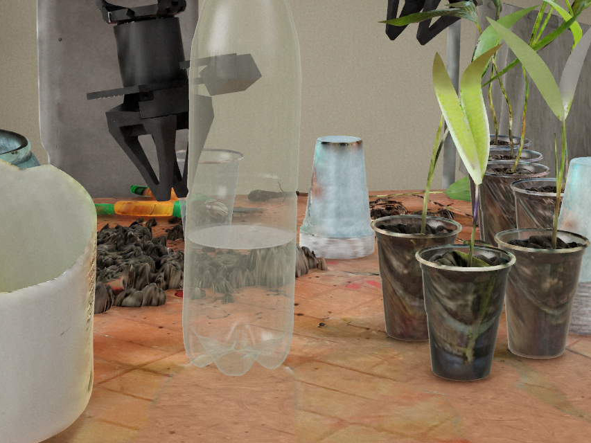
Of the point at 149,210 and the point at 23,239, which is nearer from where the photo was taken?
the point at 23,239

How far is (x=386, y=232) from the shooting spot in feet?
3.816

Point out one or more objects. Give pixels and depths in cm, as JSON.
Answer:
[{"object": "clear water bottle", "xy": [245, 120], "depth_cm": 104.6}, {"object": "planted cup", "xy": [468, 351], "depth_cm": 108.5}, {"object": "stacked cup", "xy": [334, 181], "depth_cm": 143.3}]

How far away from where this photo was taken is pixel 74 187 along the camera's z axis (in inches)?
41.23

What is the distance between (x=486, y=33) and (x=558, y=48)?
90.3cm

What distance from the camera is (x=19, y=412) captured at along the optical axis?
931 mm

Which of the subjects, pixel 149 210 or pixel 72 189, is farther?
pixel 149 210

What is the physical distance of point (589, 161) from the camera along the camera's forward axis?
1.211 m

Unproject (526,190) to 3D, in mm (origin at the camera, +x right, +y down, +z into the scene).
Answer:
(204, -27, 1324)

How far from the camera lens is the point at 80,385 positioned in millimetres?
980

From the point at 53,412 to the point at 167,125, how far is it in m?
0.372

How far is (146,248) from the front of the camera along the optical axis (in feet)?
4.619

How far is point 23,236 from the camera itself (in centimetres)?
109.1

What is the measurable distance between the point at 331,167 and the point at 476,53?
31.1 centimetres

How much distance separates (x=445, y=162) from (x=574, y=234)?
141.4 cm

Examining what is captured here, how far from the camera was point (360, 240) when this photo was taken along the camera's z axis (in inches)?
56.91

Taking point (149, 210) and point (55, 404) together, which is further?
point (149, 210)

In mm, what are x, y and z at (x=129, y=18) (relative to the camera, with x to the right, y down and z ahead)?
(-139, -171, 1266)
